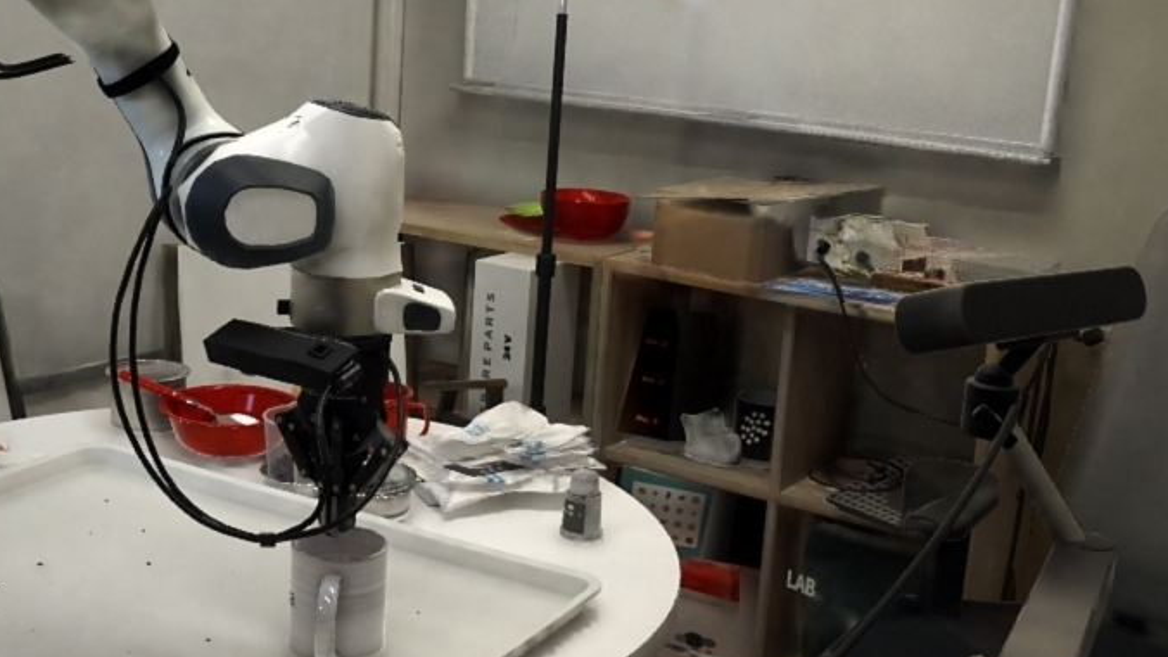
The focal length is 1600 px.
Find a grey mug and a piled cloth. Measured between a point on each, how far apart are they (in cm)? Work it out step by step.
Grey mug: at (346, 580), depth ≈ 130.5 cm
Piled cloth: at (545, 438), depth ≈ 177.6 cm
Offset in the image plane ≈ 17.7 cm
Depth offset = 177.6 - 130.5 = 47.1 cm
Total distance = √(offset in the image plane² + depth offset²) = √(17.7² + 47.1²) = 50.3 cm
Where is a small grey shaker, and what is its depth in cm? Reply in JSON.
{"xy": [586, 523], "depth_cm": 164.6}
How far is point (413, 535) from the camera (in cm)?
156.9
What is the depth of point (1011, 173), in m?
2.660
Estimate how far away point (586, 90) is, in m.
3.064
